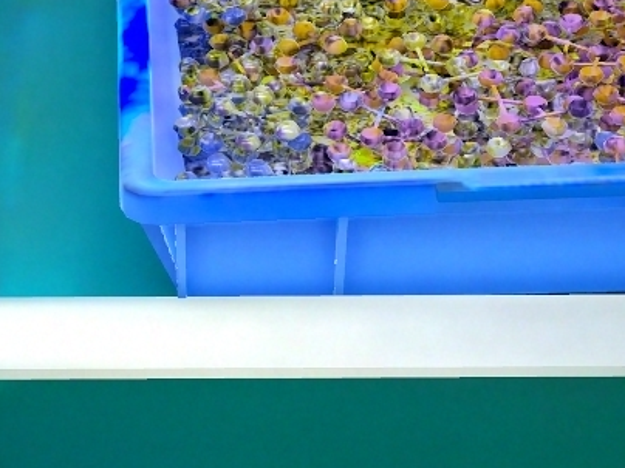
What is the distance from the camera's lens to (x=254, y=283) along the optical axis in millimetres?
927

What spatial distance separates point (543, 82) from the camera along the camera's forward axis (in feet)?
3.434

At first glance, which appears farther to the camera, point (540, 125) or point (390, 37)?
point (390, 37)

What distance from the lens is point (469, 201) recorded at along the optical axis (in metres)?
0.889

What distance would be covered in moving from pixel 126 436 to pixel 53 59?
0.261 metres

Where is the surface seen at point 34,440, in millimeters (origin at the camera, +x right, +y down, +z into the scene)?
(-88, 66, 863)

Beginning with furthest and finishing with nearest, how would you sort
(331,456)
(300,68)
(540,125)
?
(300,68), (540,125), (331,456)

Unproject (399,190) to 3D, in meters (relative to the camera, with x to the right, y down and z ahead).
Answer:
(0.029, -0.014, 0.891)

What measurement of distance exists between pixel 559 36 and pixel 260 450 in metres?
0.295

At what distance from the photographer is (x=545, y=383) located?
89.3cm

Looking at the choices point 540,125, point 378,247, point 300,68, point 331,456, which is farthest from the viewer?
point 300,68

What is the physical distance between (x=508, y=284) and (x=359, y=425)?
3.66 inches

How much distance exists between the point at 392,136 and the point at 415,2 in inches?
4.89

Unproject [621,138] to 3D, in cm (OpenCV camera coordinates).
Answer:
(10.9, -3.4, 96.1)

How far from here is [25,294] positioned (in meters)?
0.939

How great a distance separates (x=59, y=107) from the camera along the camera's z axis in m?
1.051

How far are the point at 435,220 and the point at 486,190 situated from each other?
0.099ft

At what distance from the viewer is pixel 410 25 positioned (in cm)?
108.5

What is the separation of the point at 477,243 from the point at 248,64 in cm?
16.6

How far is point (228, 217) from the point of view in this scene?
891mm

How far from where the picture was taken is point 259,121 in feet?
3.208

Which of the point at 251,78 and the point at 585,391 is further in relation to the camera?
the point at 251,78

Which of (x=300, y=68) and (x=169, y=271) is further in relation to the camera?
(x=300, y=68)
